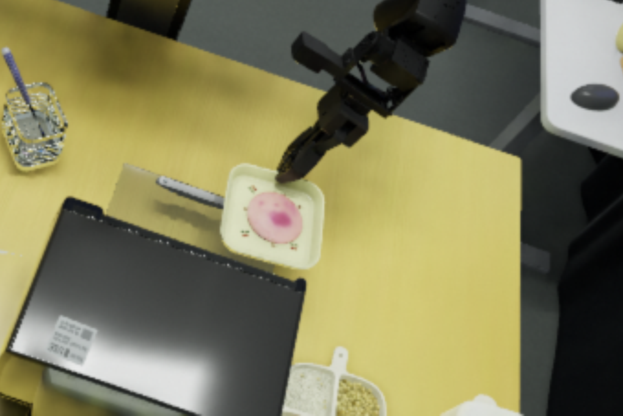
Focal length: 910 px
Please work out how wide the white square food dish at (x=248, y=246) is. No need to be exact. Around 16 cm, I'd say.
how far between the spoon at (x=13, y=72) and the white square food dish at (x=248, y=246)
No need to be exact. The distance is about 44 cm.
